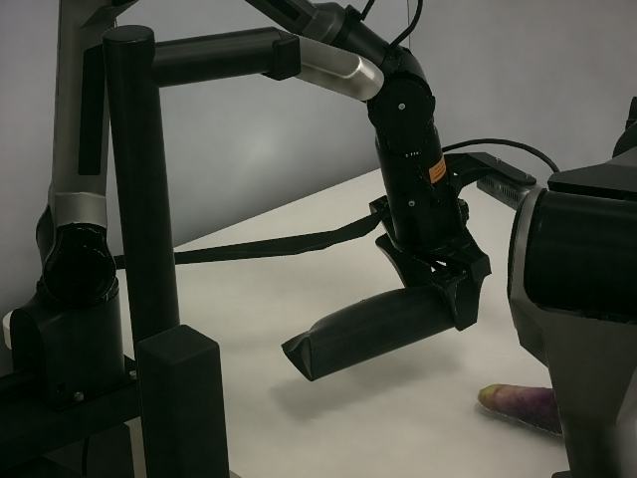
The estimated distance from the black case at 406,315 to the purple eggplant at 532,413 is 14 cm.
The estimated distance from the spot at pixel 501,452 to the spot at pixel 336,123 is 63 cm.
The estimated distance from the spot at pixel 279,44 to the spot at pixel 153,333 is 22 cm.
The estimated distance from the spot at pixel 132,403 to the spot at pixel 436,95 is 71 cm.
Of the black case at 406,315 and the spot at pixel 436,95, the camera is closer to the black case at 406,315.
The depth of the purple eggplant at 532,413 is 167 cm.
Of the spot at pixel 163,217 and the spot at pixel 336,123, the lower depth value goes to the spot at pixel 163,217.
Looking through the camera, the spot at pixel 153,333 is about 128 cm away.
